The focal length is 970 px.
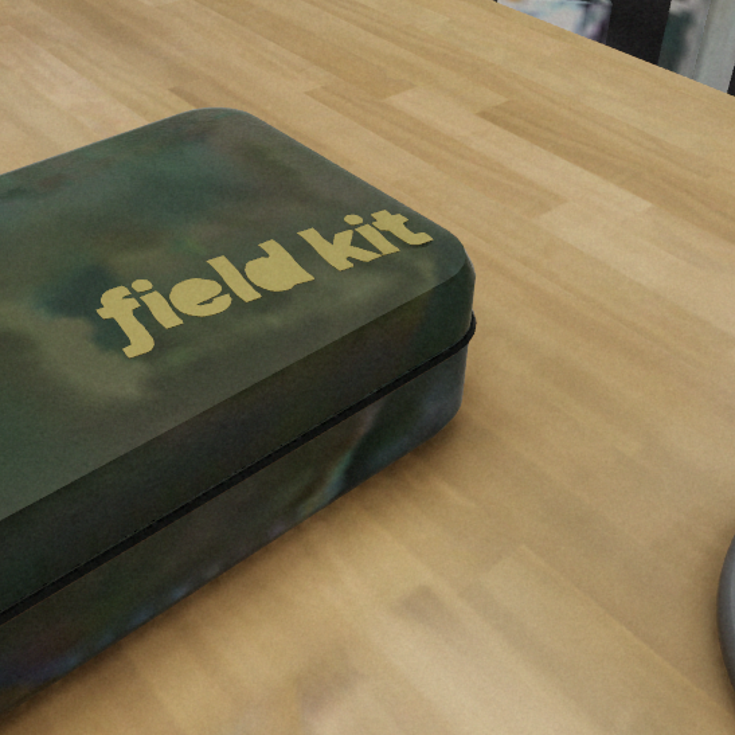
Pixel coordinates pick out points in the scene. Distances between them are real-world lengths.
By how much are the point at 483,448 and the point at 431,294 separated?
67 mm

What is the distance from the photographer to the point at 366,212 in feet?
0.973

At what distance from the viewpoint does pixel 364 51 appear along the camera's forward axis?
0.556 metres

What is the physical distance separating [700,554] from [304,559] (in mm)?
117

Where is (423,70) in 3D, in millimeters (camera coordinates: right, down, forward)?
(31, -166, 538)

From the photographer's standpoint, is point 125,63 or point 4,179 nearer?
point 4,179

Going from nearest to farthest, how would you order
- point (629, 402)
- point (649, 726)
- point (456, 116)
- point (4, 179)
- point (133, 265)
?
point (649, 726)
point (133, 265)
point (4, 179)
point (629, 402)
point (456, 116)

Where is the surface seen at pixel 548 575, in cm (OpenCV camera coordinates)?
(5.2, 6.0, 28.0)

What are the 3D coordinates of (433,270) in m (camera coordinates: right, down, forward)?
(0.019, -0.028, 0.277)

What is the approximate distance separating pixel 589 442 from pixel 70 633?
0.564 feet

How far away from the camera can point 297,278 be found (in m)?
0.269

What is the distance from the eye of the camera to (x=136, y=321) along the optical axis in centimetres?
25.3

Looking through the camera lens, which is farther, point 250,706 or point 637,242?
point 637,242

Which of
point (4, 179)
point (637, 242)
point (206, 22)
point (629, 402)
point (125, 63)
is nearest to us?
point (4, 179)

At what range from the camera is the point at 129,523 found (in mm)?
232

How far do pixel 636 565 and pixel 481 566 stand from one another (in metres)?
0.045

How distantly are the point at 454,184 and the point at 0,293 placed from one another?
0.783ft

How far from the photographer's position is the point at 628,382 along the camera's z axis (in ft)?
1.128

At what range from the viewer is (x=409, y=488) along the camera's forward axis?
0.304m

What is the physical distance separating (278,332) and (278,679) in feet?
0.295

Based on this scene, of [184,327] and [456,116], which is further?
[456,116]

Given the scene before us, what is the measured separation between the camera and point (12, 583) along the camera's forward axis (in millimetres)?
216

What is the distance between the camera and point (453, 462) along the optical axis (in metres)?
0.313
